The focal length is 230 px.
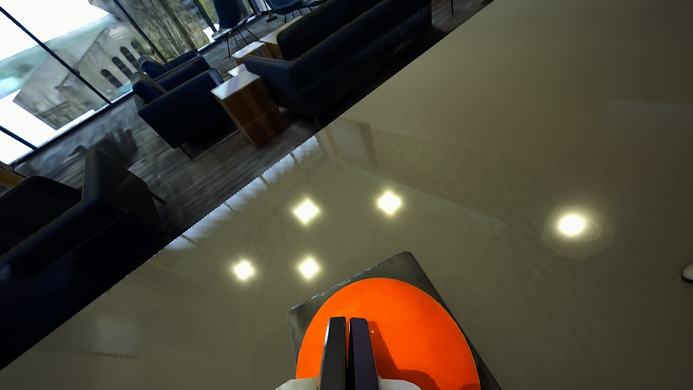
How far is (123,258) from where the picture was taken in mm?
1395

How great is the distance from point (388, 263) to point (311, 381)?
0.322 ft

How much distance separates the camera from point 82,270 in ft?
4.22

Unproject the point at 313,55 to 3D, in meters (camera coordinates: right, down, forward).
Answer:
(-0.239, -0.992, 1.658)

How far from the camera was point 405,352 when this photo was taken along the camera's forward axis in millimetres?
92

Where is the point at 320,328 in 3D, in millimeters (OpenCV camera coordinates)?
(-13, 65, 112)

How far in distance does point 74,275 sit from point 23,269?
18.4 centimetres

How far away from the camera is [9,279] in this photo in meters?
1.11

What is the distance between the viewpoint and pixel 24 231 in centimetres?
117.7

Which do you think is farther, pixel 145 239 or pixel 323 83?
pixel 323 83

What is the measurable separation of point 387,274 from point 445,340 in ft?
0.17

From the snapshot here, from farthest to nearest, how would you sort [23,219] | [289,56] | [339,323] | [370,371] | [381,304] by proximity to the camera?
[289,56] > [23,219] > [381,304] > [339,323] > [370,371]

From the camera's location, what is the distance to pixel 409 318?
0.337 feet

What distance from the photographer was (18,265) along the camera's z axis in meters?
1.11

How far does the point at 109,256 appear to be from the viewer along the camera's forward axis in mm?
1347

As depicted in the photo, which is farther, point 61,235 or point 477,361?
point 61,235

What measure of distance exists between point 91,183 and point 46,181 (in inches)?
6.33
